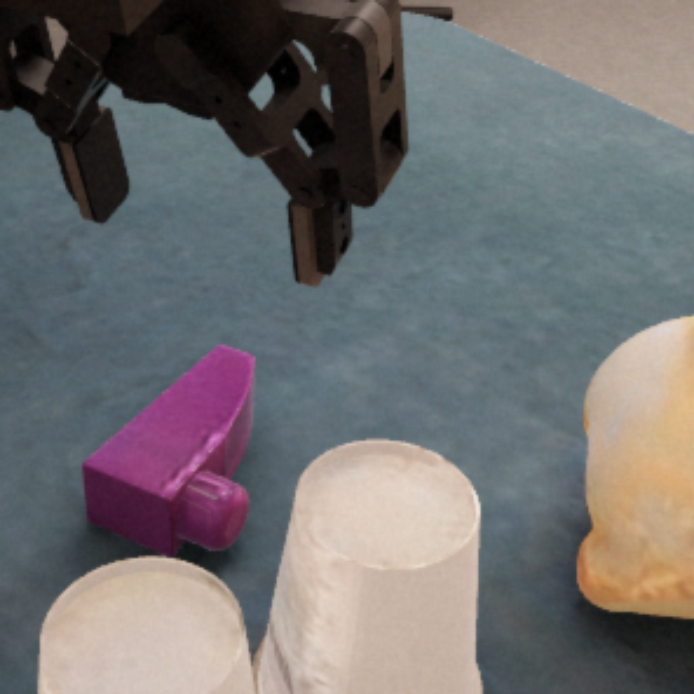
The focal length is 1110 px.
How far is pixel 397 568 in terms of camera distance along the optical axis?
0.296 metres

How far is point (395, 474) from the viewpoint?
1.094 feet

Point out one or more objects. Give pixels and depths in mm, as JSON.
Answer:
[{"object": "white paper cups", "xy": [392, 556], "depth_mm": 306}]

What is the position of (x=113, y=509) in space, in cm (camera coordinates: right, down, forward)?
(-9.1, 6.3, 43.3)

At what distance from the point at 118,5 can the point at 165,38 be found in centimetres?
8.4

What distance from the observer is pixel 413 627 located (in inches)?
12.14

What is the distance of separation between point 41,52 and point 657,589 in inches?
11.13

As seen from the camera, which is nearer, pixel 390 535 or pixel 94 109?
pixel 390 535

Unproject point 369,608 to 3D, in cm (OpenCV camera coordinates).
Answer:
(0.6, 7.1, 30.3)

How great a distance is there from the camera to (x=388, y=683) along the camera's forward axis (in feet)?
1.043

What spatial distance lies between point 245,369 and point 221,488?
7.3 cm

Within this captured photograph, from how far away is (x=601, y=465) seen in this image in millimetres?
406

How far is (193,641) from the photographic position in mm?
293

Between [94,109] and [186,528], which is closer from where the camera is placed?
[94,109]

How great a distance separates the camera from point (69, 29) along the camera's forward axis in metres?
0.330

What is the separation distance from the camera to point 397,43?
307 millimetres

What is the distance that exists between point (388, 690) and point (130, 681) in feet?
0.255

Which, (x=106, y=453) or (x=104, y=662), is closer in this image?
(x=104, y=662)
